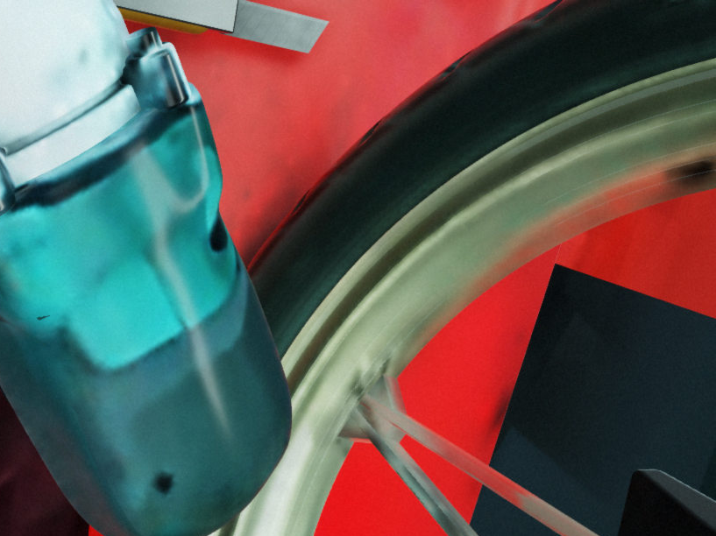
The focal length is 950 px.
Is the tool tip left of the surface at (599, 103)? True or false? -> true
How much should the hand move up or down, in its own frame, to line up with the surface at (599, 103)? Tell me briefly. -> The gripper should go 0.039 metres down.
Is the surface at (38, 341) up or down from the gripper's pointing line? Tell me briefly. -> It's down.
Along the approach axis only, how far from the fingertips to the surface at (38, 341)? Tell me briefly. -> Looks like 0.064 metres.
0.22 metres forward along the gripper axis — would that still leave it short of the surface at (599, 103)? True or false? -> true
